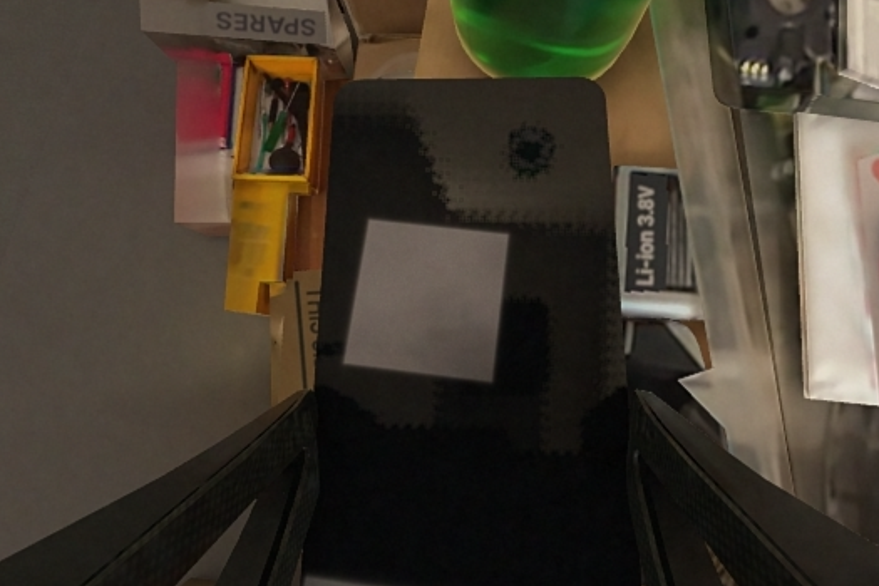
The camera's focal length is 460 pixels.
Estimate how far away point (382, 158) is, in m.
0.117
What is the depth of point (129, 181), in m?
0.928
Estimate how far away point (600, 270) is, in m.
0.111
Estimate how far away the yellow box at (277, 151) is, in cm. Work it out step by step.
True size ≈ 46.5 cm
Edge pixels: (260, 314), (288, 55)
Apparent size = √((288 - 260)² + (314 - 55)²) = 261 px
Distance from the camera = focal length · true size / apparent size = 460 · 46.5 / 261 = 82.0 cm
